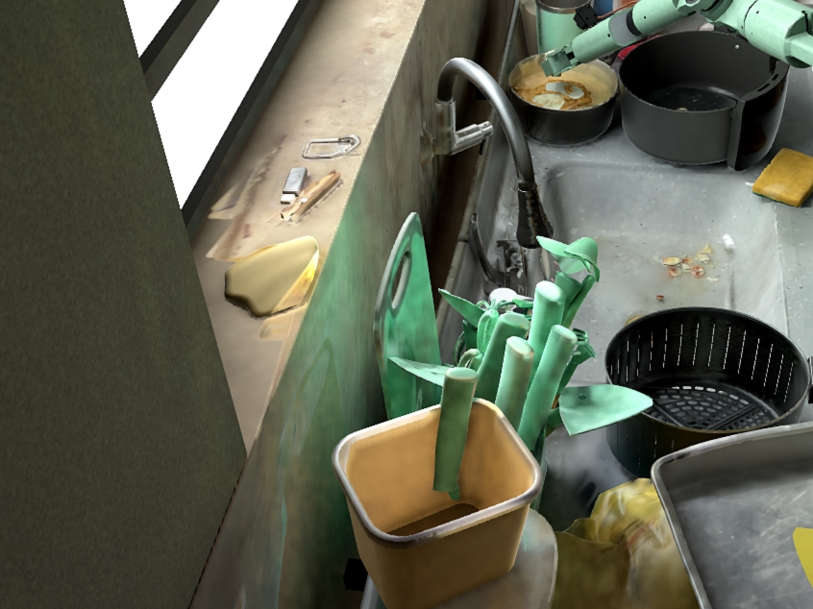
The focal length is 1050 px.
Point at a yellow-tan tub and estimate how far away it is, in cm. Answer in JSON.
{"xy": [381, 469], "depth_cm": 82.6}
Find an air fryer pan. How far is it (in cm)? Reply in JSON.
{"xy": [694, 83], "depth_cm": 170.6}
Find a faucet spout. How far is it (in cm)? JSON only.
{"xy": [529, 209], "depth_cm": 118.8}
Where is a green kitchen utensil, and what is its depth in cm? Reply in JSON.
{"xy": [528, 433], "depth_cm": 90.9}
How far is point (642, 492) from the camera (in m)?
1.059
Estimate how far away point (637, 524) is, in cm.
101.7
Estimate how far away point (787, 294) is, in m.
1.370
